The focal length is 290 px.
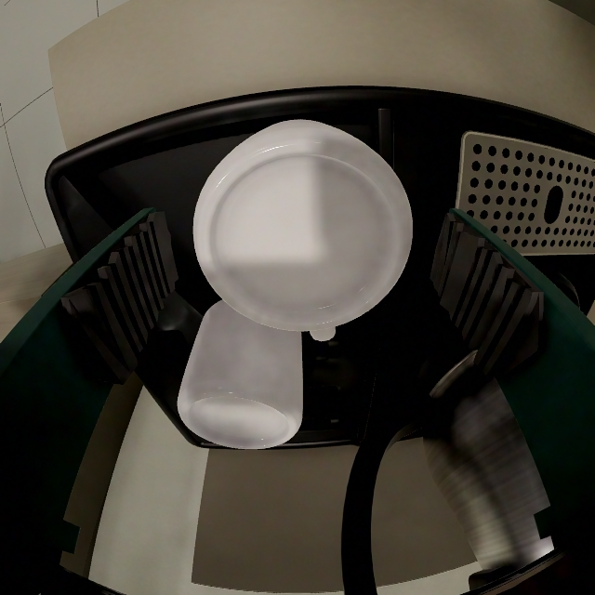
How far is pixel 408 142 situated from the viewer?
0.135m

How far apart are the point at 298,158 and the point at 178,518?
1.271 feet

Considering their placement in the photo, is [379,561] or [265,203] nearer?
[265,203]

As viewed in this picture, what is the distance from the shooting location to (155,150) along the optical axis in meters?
0.135

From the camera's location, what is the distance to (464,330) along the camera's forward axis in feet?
0.210

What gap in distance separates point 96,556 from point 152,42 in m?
0.509

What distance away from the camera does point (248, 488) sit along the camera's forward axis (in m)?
0.270

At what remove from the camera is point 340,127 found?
0.434 ft

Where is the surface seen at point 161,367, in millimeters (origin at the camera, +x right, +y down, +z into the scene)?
(-105, 54, 203)

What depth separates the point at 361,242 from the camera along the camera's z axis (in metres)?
0.081

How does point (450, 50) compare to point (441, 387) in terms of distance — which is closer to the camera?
point (450, 50)

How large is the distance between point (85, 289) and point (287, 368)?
0.351 ft

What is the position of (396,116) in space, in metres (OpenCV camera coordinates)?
(0.052, -0.096, 0.127)

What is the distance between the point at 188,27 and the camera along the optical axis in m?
0.096

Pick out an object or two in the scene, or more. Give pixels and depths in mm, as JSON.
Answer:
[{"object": "white cup", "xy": [301, 226], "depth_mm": 78}, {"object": "steel drip grate", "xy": [501, 191], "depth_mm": 122}]

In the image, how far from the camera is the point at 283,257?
84 mm

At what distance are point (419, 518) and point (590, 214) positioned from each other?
1.021 ft

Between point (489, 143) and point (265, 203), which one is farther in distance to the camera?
point (489, 143)
